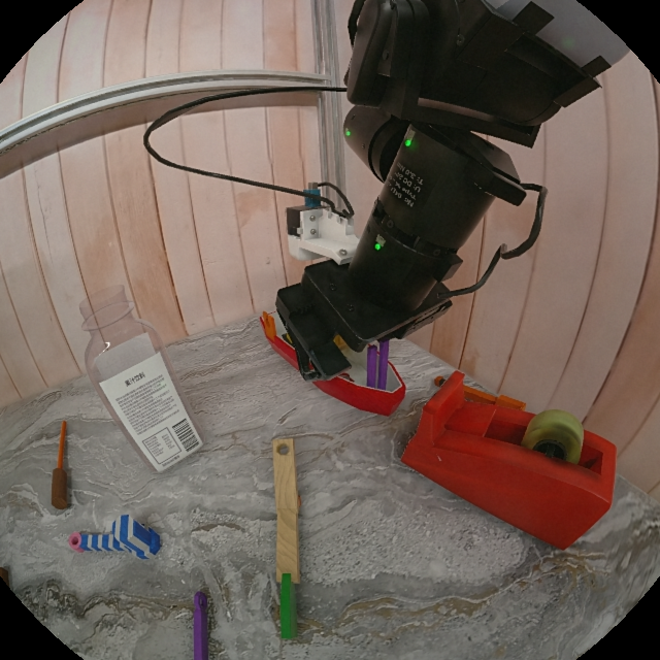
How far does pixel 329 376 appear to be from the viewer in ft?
0.554

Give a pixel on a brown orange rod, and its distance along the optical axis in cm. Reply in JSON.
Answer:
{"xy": [59, 472], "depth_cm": 15.0}

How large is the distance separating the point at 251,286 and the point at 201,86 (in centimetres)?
32.3

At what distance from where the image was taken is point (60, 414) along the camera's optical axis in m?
0.232

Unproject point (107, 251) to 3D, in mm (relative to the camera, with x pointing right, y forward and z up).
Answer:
(-319, 309, 113)

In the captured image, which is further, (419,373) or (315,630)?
(419,373)

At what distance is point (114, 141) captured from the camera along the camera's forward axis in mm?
251

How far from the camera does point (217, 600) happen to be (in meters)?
0.105

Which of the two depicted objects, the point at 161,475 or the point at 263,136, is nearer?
the point at 161,475

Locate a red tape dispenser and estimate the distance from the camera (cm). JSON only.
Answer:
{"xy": [528, 499], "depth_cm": 12.1}

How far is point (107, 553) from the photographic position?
0.373ft

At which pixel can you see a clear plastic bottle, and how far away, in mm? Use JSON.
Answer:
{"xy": [146, 376], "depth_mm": 159}

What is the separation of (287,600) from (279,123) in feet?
1.761

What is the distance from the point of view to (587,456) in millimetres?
118

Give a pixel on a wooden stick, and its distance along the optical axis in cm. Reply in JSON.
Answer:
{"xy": [288, 578], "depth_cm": 11.1}

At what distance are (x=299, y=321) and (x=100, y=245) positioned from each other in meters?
0.350

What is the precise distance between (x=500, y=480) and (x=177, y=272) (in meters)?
0.451

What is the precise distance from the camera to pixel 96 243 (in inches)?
11.63

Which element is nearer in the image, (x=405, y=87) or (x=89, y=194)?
(x=405, y=87)

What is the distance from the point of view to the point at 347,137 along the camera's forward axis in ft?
0.589

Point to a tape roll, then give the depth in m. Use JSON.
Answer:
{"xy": [551, 434], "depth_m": 0.120}

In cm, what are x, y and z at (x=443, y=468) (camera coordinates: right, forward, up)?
(7.7, 16.6, -9.4)
